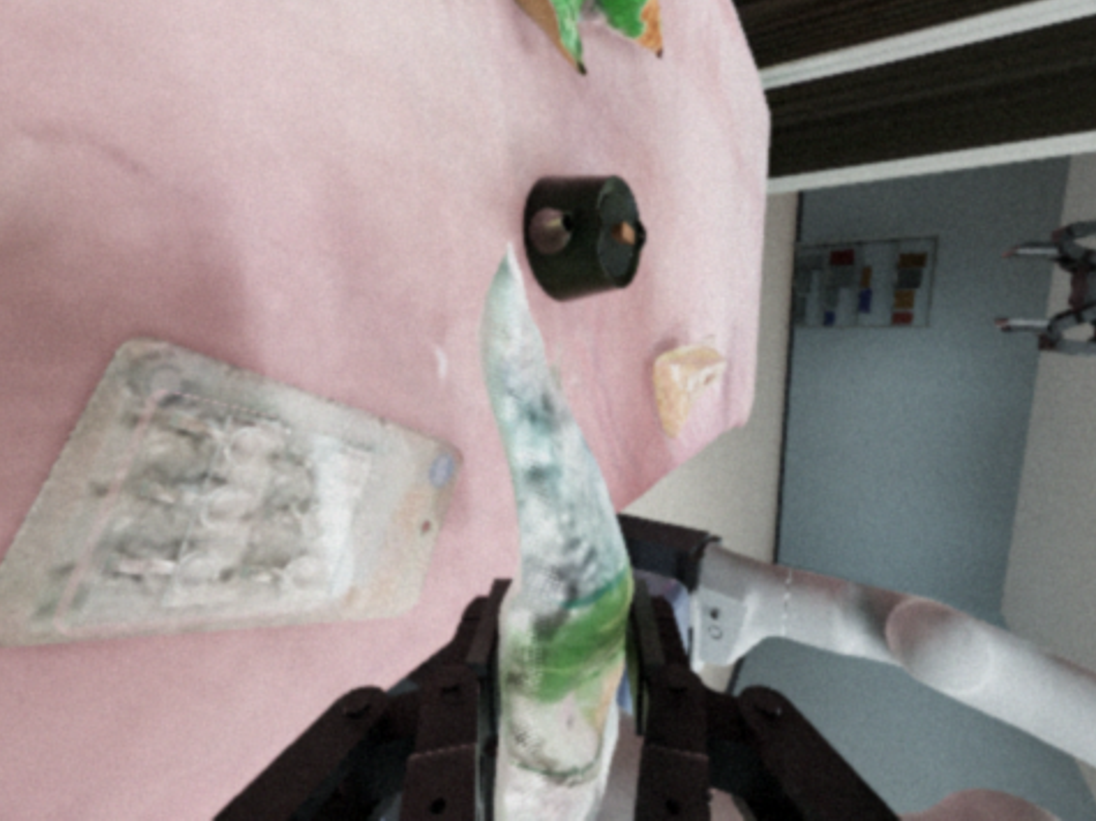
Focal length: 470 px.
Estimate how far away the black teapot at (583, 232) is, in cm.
33.0
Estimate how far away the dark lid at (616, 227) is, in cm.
33.2
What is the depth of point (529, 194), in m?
0.340
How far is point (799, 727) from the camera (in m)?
0.096
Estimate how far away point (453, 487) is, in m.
0.297
